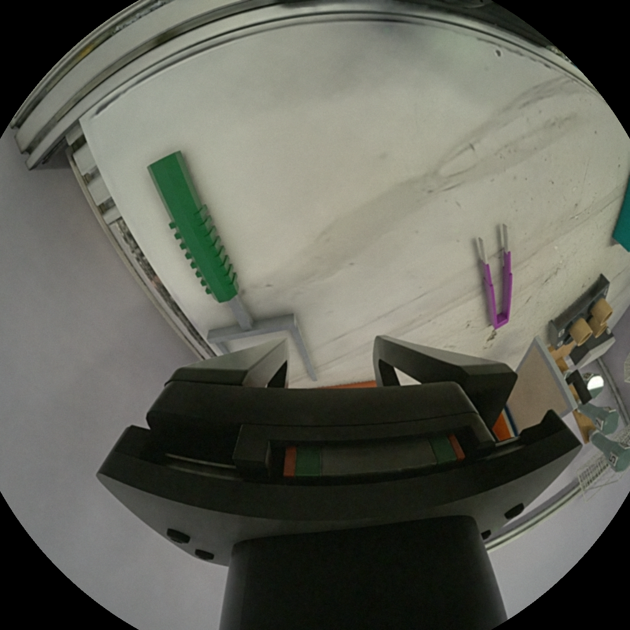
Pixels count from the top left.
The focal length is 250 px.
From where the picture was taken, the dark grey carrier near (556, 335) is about 27.3 cm away.
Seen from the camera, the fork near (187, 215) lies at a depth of 12.2 cm.
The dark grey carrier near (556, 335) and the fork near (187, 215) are 50.6 cm apart.
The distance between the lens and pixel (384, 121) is 10.9 cm.
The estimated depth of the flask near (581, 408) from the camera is 27.5 cm.
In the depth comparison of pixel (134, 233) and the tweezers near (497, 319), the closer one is pixel (134, 233).
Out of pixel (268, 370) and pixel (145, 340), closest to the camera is pixel (268, 370).
